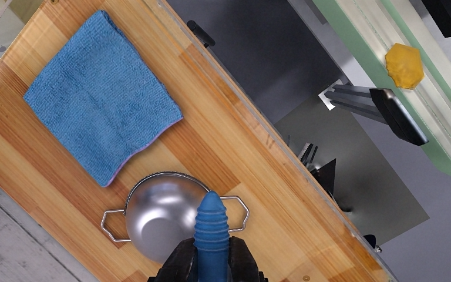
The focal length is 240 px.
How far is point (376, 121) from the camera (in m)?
0.678
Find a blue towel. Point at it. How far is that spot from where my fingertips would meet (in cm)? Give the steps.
Where the fingertips would meet: pixel (212, 250), depth ≈ 15.8 cm
Blue towel: pixel (94, 68), depth ≈ 19.5 cm
Forward = object depth - fingertip depth = 19.5 - 15.8 = 3.7 cm
Right of the fingertips ≈ -9.8 cm
Down from the fingertips ≈ -13.1 cm
Straight-line distance = sqrt(forward^2 + right^2 + down^2) = sqrt(3.7^2 + (-9.8)^2 + (-13.1)^2) = 16.8 cm
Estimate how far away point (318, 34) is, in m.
0.481
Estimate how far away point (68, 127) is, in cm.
20.9
